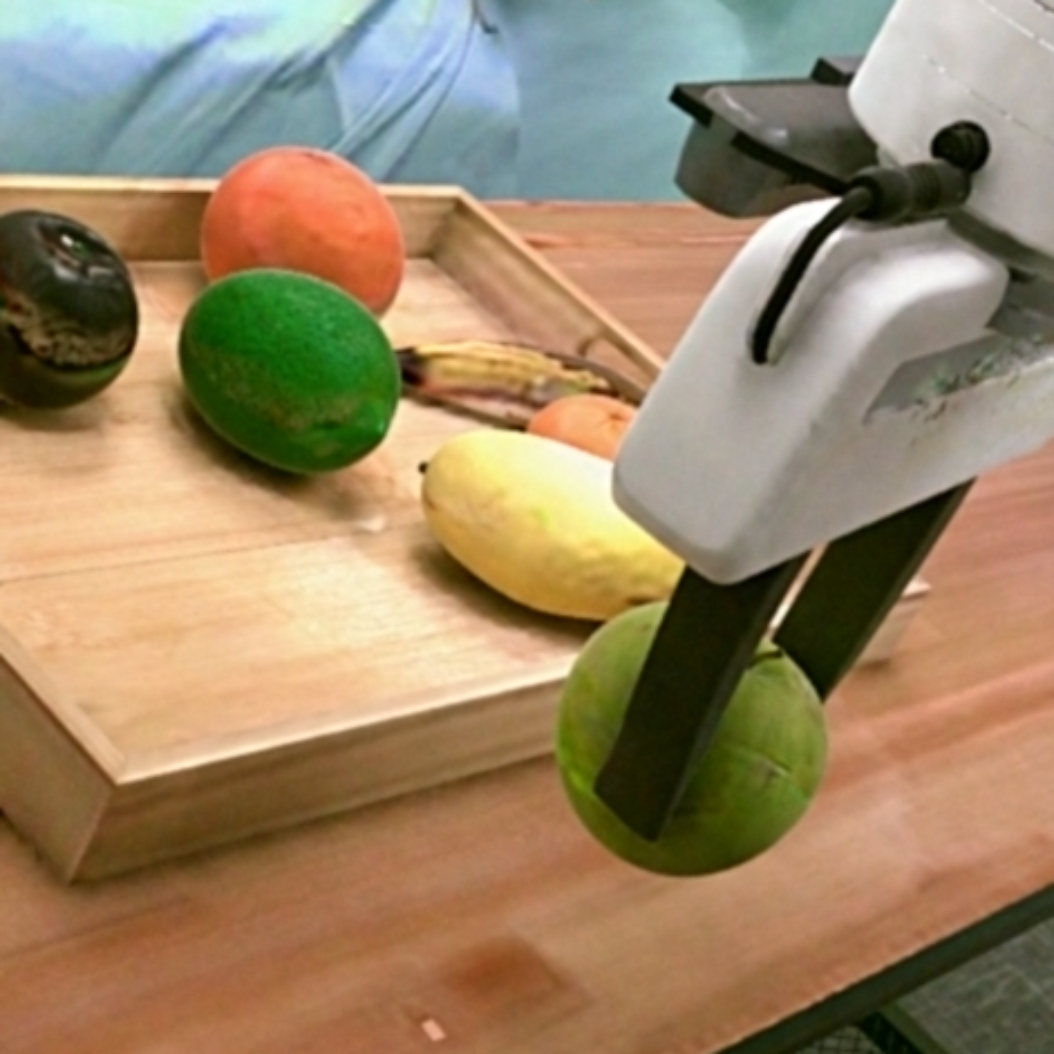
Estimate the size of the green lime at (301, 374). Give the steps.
Actual size ≈ 8.2 cm
Opposite edges: (183, 315), (393, 420)
Size in the image = √((393 - 183)² + (420 - 315)²) = 235 px
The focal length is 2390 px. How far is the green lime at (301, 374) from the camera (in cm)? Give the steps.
Distance = focal length · actual size / size in the image = 2390 · 8.2 / 235 = 83.4 cm
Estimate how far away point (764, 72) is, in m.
1.701
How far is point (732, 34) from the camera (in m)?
1.692
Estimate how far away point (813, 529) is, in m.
0.518
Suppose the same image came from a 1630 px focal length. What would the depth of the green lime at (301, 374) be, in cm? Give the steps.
Distance = focal length · actual size / size in the image = 1630 · 8.2 / 235 = 56.9 cm
